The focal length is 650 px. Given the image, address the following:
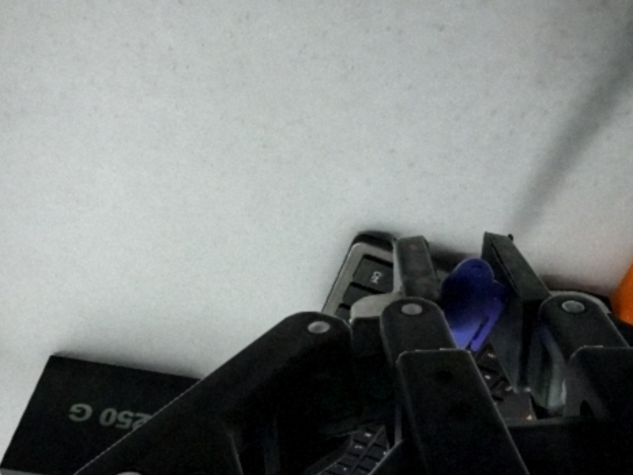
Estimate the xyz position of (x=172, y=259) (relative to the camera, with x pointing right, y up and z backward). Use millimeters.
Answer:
(-75, -11, -343)

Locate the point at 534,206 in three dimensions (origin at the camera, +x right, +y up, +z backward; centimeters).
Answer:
(9.7, 1.4, -28.9)

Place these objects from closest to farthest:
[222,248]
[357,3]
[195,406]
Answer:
[195,406] < [357,3] < [222,248]

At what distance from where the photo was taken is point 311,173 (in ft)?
0.95

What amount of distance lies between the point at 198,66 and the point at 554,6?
133 mm

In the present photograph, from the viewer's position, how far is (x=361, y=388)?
0.12 meters

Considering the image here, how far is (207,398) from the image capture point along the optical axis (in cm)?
10.2

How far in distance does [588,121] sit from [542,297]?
0.476 feet

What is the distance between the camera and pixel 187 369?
0.42 m

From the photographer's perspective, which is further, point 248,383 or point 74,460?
point 74,460

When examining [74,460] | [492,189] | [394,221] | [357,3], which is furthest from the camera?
[74,460]

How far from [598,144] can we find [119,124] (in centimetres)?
19.9

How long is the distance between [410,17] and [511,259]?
0.12 m

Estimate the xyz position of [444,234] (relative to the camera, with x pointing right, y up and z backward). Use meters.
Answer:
(0.061, 0.001, -0.308)

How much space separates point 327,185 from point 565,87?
0.11 m

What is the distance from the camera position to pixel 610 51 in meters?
0.23

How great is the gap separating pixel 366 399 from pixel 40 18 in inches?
8.01

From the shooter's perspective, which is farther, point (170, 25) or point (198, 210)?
point (198, 210)

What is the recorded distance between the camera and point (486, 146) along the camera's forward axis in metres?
0.27

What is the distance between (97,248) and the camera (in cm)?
34.4

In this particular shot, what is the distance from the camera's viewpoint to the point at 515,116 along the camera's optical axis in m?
0.26

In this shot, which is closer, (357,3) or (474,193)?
(357,3)

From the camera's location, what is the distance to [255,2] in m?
0.23
